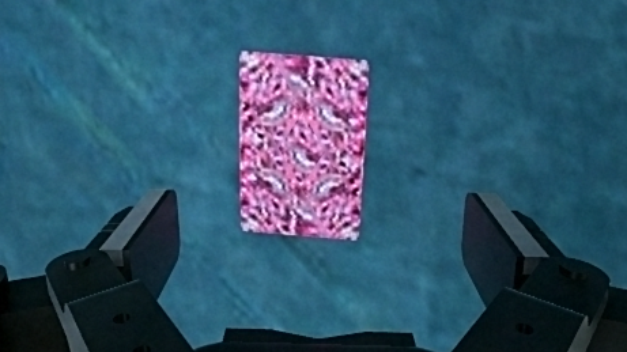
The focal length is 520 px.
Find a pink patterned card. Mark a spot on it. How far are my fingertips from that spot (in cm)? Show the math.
Where the fingertips would meet: pixel (318, 216), depth: about 15.1 cm
Pink patterned card: pixel (313, 197), depth: about 24.3 cm
Ahead = object depth - fingertip depth = 24.3 - 15.1 = 9.2 cm
Right of the fingertips: about 0.3 cm
Down from the fingertips: about 0.9 cm
Distance = sqrt(ahead^2 + right^2 + down^2) = sqrt(9.2^2 + 0.3^2 + 0.9^2) = 9.2 cm
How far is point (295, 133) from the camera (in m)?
0.235
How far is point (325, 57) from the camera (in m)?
0.225
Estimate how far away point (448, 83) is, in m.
0.228
